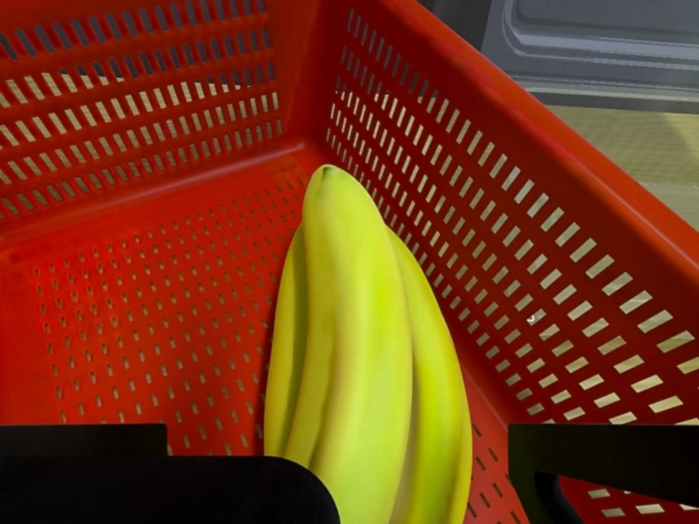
Input: i need the depth for the red plastic basket at (673, 285)
Output: around 109 mm
Input: How far is the spot at pixel (231, 234) to the red plastic basket at (673, 285)?
Output: around 202 mm
Input: Say the depth of the spot at pixel (246, 97).
Output: around 231 mm
Input: Please give distance of the spot at pixel (596, 407) from the spot at pixel (229, 76).
Output: around 238 mm
Input: what's the real distance the spot at pixel (680, 409) to the spot at pixel (246, 97)
Output: around 246 mm
